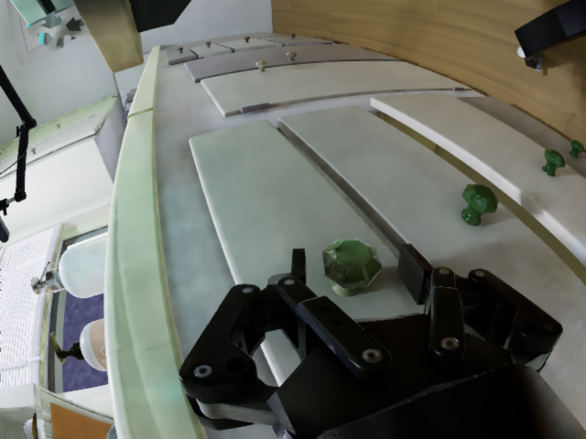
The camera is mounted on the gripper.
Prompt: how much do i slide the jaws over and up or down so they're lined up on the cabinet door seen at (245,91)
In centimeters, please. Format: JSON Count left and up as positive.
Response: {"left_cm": 12.8, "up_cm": 16.4}

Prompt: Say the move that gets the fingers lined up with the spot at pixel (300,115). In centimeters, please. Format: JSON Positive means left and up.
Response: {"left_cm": 2.6, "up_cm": 10.3}

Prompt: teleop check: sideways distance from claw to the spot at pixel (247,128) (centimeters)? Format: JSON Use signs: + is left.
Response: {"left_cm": 9.5}

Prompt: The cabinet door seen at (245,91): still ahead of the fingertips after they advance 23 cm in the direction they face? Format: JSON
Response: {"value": true}

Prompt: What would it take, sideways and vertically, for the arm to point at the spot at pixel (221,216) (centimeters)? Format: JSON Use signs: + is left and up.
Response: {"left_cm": 9.5, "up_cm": 1.1}

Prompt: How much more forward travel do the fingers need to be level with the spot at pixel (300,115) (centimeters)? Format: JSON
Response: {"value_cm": 24.9}

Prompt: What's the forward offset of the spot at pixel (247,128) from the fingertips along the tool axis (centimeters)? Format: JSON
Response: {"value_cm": 20.8}

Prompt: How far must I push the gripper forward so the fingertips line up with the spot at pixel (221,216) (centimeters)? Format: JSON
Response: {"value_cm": 5.5}

